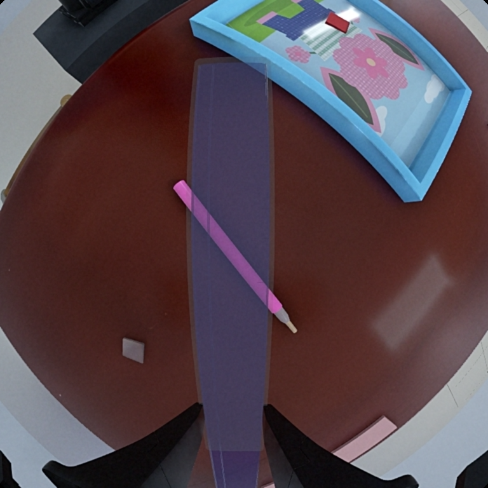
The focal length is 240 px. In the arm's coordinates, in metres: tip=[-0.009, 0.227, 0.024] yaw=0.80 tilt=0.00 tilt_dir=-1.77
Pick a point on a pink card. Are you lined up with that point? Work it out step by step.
Pink card: pixel (383, 427)
Going straight down, the gripper lands at: (236, 363)
Offset right in the picture ≈ 0.133 m
Offset up in the picture ≈ -0.092 m
Picture right, in the arm's axes = (cos(yaw), sin(yaw)) = (cos(0.80), sin(0.80)) = (0.697, 0.717)
Picture up, in the arm's axes = (-sin(yaw), cos(yaw)) = (-0.717, 0.697)
Move = offset right × picture right + offset up × picture up = 0.133 × (0.697, 0.717) + (-0.092) × (-0.717, 0.697) = (0.159, 0.031) m
Target = tip + move = (-0.009, 0.227) + (0.159, 0.031) = (0.150, 0.258) m
Distance to move = √(0.159² + 0.031²) = 0.162 m
Lined up (within 0.02 m)? 0.162 ≥ 0.02, so no
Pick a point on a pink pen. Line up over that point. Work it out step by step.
Pink pen: pixel (283, 318)
Going straight down, the gripper lands at: (236, 363)
Offset right in the picture ≈ 0.027 m
Offset up in the picture ≈ 0.035 m
Picture right, in the arm's axes = (cos(yaw), sin(yaw)) = (cos(0.80), sin(0.80)) = (0.697, 0.717)
Picture up, in the arm's axes = (-sin(yaw), cos(yaw)) = (-0.717, 0.697)
Move = offset right × picture right + offset up × picture up = 0.027 × (0.697, 0.717) + 0.035 × (-0.717, 0.697) = (-0.006, 0.044) m
Target = tip + move = (-0.009, 0.227) + (-0.006, 0.044) = (-0.015, 0.271) m
Distance to move = √((-0.006)² + 0.044²) = 0.044 m
Lined up before moving (within 0.02 m)? 0.044 ≥ 0.02, so no
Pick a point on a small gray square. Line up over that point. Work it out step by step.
Small gray square: pixel (136, 353)
Going straight down, the gripper lands at: (236, 363)
Offset right in the picture ≈ -0.068 m
Offset up in the picture ≈ 0.002 m
Picture right, in the arm's axes = (cos(yaw), sin(yaw)) = (cos(0.80), sin(0.80)) = (0.697, 0.717)
Picture up, in the arm's axes = (-sin(yaw), cos(yaw)) = (-0.717, 0.697)
Move = offset right × picture right + offset up × picture up = -0.068 × (0.697, 0.717) + 0.002 × (-0.717, 0.697) = (-0.049, -0.047) m
Target = tip + move = (-0.009, 0.227) + (-0.049, -0.047) = (-0.058, 0.180) m
Distance to move = √((-0.049)² + (-0.047)²) = 0.068 m
Lined up before moving (within 0.02 m)? 0.068 ≥ 0.02, so no
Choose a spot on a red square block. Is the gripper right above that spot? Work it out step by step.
Red square block: pixel (332, 20)
Going straight down, the gripper lands at: (236, 363)
Offset right in the picture ≈ 0.069 m
Offset up in the picture ≈ 0.244 m
Picture right, in the arm's axes = (cos(yaw), sin(yaw)) = (cos(0.80), sin(0.80)) = (0.697, 0.717)
Picture up, in the arm's axes = (-sin(yaw), cos(yaw)) = (-0.717, 0.697)
Move = offset right × picture right + offset up × picture up = 0.069 × (0.697, 0.717) + 0.244 × (-0.717, 0.697) = (-0.127, 0.220) m
Target = tip + move = (-0.009, 0.227) + (-0.127, 0.220) = (-0.136, 0.447) m
Distance to move = √((-0.127)² + 0.220²) = 0.254 m
Lined up (within 0.02 m)? 0.254 ≥ 0.02, so no
